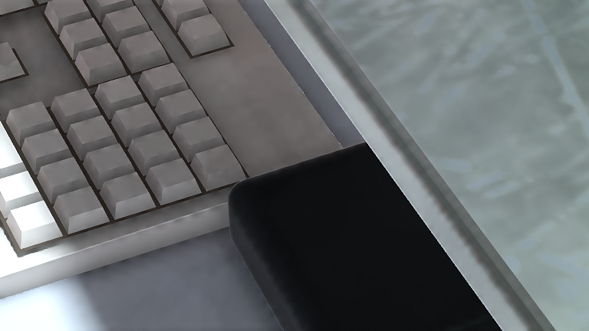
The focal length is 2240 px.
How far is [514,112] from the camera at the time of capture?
55.3cm

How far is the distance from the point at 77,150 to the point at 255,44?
97 mm

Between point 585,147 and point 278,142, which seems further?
point 278,142

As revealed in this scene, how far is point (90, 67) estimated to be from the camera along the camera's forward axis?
0.917m

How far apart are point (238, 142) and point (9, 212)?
0.097 m

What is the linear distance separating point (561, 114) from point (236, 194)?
30.6cm

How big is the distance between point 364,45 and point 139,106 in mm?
335

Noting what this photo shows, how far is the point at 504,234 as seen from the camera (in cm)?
52.0

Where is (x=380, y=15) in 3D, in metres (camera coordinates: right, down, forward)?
(0.022, -0.039, 0.582)

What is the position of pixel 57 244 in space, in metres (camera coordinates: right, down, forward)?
(-0.090, 0.030, 0.852)

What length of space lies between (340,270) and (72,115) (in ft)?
0.484

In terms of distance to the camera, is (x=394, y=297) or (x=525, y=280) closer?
(x=525, y=280)

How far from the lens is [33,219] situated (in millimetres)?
849

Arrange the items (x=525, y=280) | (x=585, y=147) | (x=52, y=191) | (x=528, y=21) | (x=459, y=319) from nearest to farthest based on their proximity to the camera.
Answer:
1. (x=525, y=280)
2. (x=585, y=147)
3. (x=528, y=21)
4. (x=459, y=319)
5. (x=52, y=191)

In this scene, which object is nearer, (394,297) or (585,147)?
(585,147)

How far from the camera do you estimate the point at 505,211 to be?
52.6cm

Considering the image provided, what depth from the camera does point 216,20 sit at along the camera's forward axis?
0.950m

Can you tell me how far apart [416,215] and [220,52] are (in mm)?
145

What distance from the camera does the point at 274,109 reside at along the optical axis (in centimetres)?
90.7

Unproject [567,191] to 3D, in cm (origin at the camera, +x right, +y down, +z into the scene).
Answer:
(6.4, 0.6, 53.1)

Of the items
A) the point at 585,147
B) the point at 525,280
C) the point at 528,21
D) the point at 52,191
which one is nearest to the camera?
the point at 525,280

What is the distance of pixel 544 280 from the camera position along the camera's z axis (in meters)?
0.508

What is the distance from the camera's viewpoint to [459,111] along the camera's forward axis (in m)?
0.553
